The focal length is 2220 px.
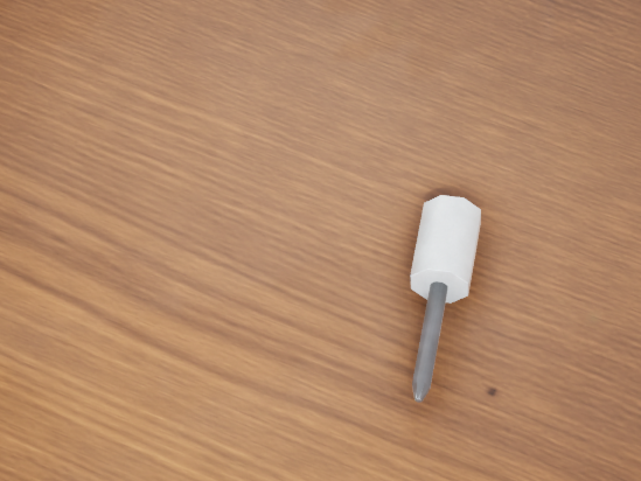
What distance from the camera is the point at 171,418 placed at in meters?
0.525

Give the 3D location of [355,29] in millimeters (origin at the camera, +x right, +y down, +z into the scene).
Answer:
(9, -56, 589)

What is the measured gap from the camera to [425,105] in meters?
0.573

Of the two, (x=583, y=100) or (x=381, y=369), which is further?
(x=583, y=100)

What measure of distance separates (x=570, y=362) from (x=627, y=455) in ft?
0.092

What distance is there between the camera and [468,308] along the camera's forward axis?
53.8cm

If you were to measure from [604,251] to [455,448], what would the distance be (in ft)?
0.216

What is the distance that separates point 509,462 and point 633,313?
0.051 meters

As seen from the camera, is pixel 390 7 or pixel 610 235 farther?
pixel 390 7

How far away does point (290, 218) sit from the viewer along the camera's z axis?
21.88 inches

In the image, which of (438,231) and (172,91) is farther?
(172,91)

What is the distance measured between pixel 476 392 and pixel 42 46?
0.156m

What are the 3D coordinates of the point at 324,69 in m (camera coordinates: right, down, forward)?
(0.001, -0.045, 0.582)

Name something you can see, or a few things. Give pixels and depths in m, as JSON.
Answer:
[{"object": "pin", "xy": [455, 249], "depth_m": 0.531}]

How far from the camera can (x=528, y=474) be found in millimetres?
512

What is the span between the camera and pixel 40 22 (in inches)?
23.48

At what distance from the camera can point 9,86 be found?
1.918 feet

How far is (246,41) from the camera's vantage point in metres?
0.589
